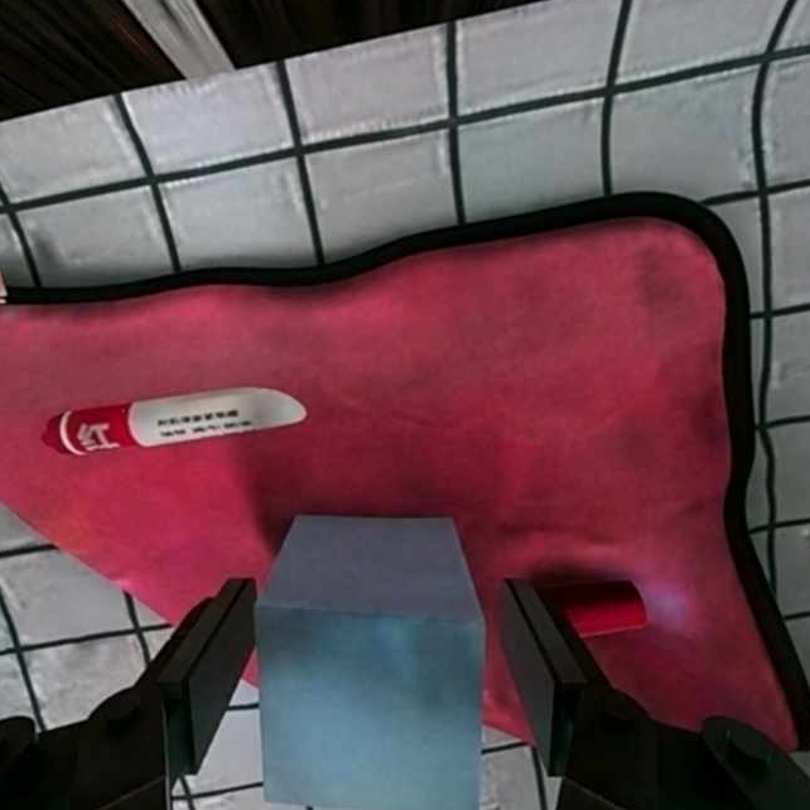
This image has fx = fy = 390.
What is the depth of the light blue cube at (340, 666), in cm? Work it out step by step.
Real span ~ 5.0 cm
Opposite edges: (257, 665), (484, 669)
Span in the image = sqrt((484 - 257)**2 + (669 - 665)**2) = 227 px
Depth = focal length * real span / span in the image = 390 * 5.0 / 227 = 8.6 cm
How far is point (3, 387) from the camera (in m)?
0.112
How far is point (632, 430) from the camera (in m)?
0.127
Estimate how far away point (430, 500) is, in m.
0.126
